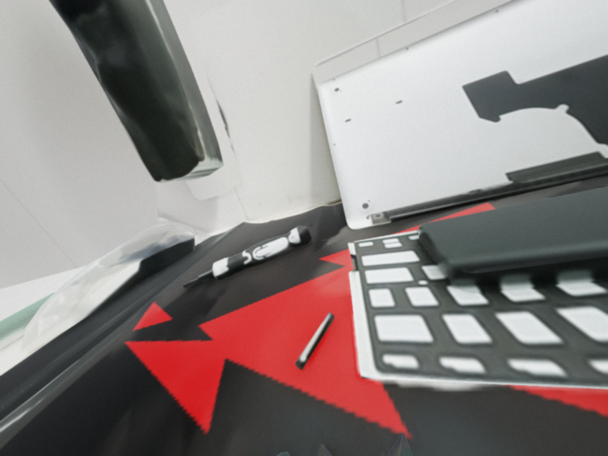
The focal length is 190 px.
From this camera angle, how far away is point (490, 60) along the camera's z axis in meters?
0.207

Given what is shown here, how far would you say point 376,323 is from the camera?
9.3 centimetres

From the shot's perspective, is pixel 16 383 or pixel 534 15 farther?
pixel 534 15

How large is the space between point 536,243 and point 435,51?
0.879 feet

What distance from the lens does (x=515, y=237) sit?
0.096m

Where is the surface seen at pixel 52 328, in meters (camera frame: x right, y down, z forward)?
(-0.244, 0.098, 0.187)

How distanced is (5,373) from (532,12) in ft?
2.001

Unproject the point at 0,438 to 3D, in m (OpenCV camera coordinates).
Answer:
(-0.162, 0.112, 0.103)

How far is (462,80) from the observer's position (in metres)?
0.210

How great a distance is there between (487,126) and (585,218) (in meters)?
0.140

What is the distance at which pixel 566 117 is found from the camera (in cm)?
16.9

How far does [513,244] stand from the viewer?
0.304ft

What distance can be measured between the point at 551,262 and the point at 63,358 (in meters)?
0.312

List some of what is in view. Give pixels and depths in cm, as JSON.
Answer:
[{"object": "dark grey power bank", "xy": [548, 243], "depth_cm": 8.7}, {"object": "clear plastic bag", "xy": [48, 325], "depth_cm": 18.6}]

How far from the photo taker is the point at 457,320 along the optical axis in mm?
82

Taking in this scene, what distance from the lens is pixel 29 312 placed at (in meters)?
0.258

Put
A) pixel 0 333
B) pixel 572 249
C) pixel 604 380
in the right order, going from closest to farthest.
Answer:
pixel 604 380, pixel 572 249, pixel 0 333

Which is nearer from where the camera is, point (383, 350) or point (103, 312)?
point (383, 350)
